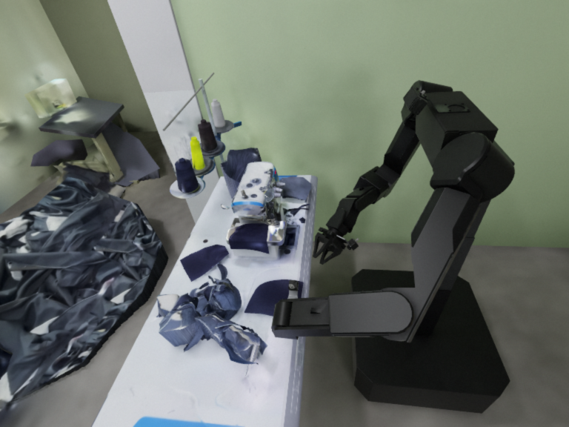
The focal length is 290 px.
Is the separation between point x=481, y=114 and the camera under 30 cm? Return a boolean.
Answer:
False
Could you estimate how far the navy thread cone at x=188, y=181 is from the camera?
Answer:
About 105.6 cm
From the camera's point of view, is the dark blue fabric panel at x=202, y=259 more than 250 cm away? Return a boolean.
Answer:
False
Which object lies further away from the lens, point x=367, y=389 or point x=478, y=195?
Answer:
Point x=367, y=389
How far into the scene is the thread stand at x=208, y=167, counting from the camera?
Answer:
About 120.5 cm
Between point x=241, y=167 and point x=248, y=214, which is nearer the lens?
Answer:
Point x=248, y=214
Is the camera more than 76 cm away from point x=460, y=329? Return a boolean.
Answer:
True
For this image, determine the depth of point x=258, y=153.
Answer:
About 159.1 cm
